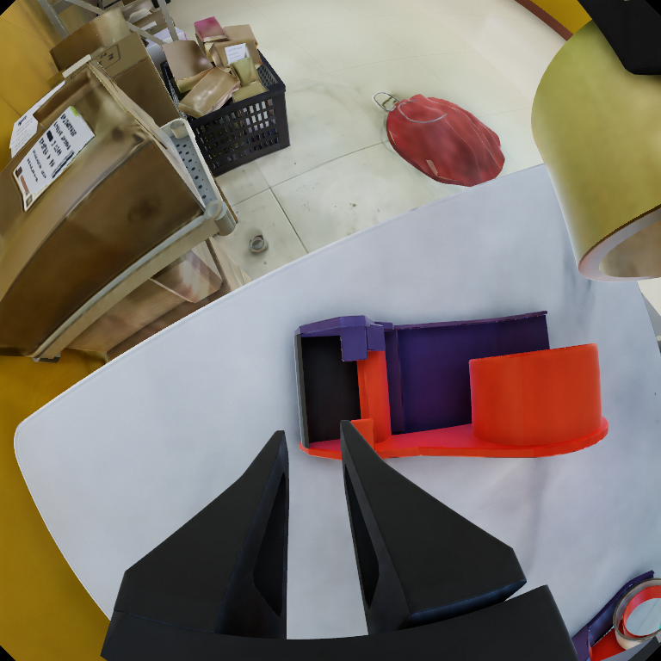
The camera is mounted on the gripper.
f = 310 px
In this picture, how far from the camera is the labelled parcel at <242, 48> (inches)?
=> About 27.4 in.
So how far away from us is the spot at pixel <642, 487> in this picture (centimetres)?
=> Looks like 17.9 cm.
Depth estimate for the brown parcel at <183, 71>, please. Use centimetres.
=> Close to 69.9 cm.
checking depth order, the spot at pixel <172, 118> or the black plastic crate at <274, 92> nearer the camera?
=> The spot at pixel <172, 118> is nearer.
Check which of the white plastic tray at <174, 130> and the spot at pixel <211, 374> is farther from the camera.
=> The white plastic tray at <174, 130> is farther.
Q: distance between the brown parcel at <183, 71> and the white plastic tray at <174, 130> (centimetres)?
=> Just about 68.8 cm.
